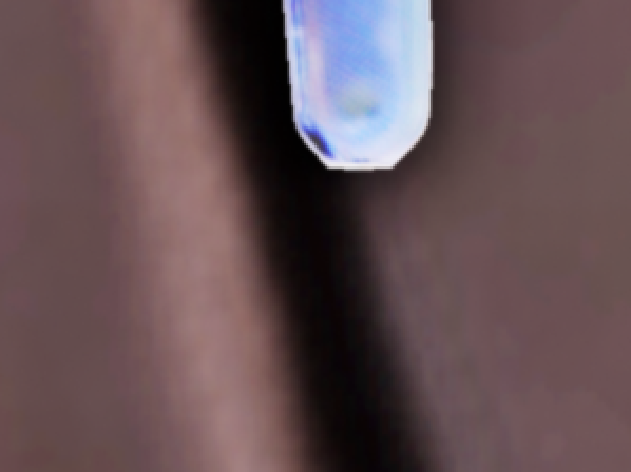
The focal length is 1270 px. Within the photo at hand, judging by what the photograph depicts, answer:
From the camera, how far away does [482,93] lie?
0.644 ft

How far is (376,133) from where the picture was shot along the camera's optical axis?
0.18 meters

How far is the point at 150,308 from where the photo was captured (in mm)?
196

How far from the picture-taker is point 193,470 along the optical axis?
0.635ft

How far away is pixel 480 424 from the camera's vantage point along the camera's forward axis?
192 millimetres

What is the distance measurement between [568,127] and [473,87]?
0.053 ft

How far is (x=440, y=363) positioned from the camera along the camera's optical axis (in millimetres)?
192

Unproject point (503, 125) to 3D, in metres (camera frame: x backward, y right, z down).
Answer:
(-0.196, 0.029, -0.017)

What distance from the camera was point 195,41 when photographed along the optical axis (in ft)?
0.64

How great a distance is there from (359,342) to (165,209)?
0.120ft

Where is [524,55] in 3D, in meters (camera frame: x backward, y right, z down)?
(-0.196, 0.033, -0.028)

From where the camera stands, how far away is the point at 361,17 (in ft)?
0.61

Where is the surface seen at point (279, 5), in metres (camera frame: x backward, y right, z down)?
(-0.195, -0.005, -0.036)

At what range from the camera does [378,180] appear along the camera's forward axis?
195mm
